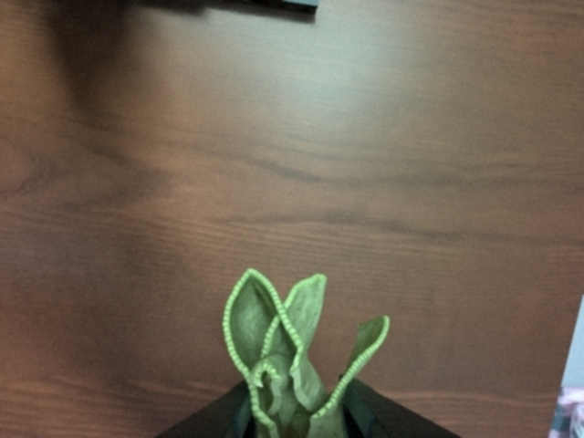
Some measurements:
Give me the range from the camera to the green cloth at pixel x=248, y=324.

18.7 cm.

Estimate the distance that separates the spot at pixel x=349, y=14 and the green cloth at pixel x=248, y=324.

29.5 cm.

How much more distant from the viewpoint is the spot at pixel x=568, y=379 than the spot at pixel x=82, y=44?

25.8 cm.

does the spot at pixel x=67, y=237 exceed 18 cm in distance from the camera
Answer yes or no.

Yes.

